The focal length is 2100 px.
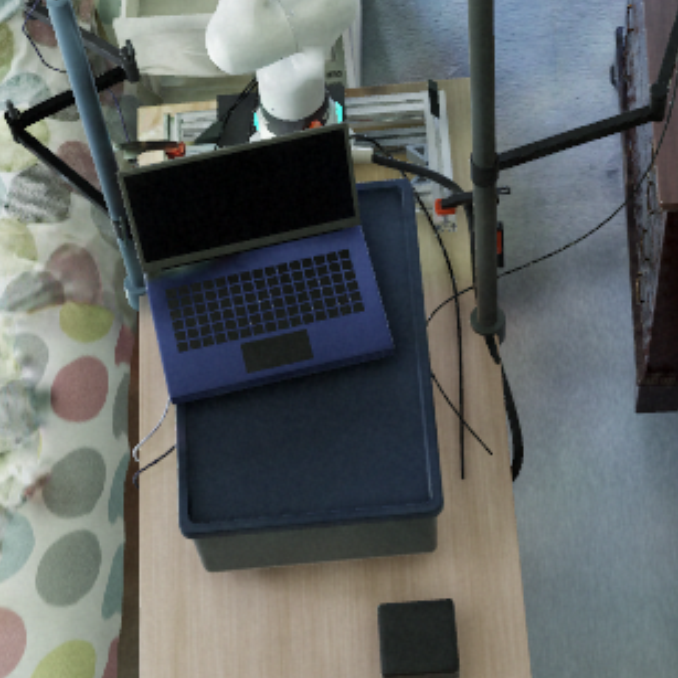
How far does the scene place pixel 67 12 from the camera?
2965mm

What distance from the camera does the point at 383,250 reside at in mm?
3357

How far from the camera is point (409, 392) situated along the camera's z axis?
127.11 inches

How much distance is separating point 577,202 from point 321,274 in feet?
4.202

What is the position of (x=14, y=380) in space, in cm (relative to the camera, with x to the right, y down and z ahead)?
(-60.1, 7.8, 387.7)

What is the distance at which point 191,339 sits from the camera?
10.712 ft

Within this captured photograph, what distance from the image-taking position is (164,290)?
3311 mm

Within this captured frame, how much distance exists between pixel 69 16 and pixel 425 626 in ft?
3.473

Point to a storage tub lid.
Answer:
(380, 473)

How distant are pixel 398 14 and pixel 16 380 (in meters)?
1.384

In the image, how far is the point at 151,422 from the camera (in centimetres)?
347.2

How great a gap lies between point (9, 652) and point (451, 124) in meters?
1.205

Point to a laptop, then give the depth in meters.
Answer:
(288,261), 3.324 meters

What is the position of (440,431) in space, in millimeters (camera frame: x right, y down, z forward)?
(166, 151, 3423)

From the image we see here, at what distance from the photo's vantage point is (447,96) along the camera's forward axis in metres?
3.749

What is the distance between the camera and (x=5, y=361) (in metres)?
3.896

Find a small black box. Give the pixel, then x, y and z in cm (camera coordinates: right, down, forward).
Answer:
(405, 630), at (10.1, 44.6, 320.5)
